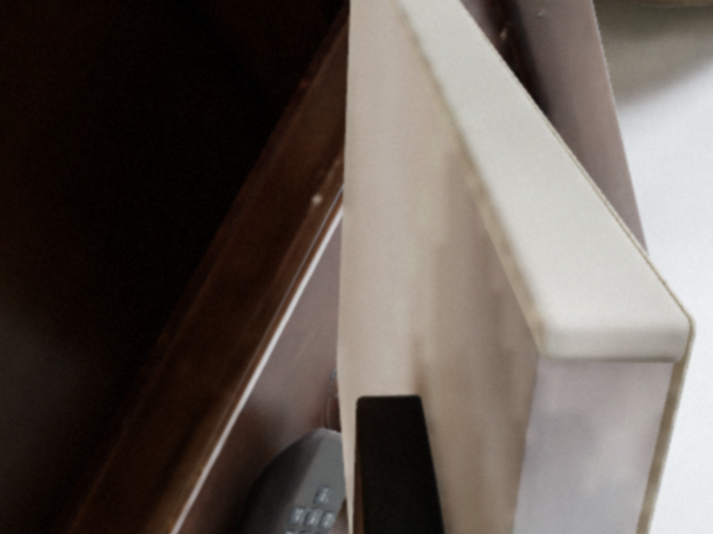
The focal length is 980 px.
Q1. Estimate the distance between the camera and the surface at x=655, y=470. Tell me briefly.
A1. Close to 0.061 m.

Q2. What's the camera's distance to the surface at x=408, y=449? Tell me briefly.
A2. Depth: 0.097 m.

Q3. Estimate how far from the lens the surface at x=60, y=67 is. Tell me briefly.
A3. About 0.408 m.

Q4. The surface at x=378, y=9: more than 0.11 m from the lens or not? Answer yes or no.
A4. yes

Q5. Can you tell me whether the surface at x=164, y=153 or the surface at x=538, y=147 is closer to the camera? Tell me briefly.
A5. The surface at x=538, y=147, by the look of it.

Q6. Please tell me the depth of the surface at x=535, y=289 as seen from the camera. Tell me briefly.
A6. 0.059 m or so.

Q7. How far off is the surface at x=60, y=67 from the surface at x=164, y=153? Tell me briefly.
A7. approx 0.079 m

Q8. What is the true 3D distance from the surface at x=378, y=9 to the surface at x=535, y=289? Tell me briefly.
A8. Somewhere around 0.109 m.

